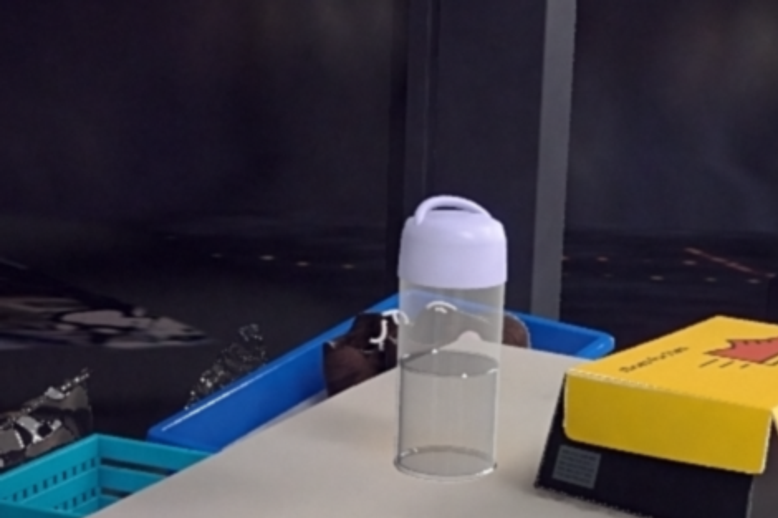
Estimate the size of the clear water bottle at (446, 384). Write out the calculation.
Physical size ≈ 11.8 cm
Edges: (442, 482), (451, 288)
Apparent size = √((451 - 442)² + (482 - 288)²) = 194 px
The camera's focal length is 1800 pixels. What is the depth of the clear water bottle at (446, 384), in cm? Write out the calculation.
Distance from the camera = focal length · physical size / apparent size = 1800 · 11.8 / 194 = 109.5 cm
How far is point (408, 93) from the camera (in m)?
2.109
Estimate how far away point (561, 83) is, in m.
2.056
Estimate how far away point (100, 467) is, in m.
1.287
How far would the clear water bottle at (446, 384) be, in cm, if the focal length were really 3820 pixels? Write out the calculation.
Distance from the camera = focal length · physical size / apparent size = 3820 · 11.8 / 194 = 232.4 cm
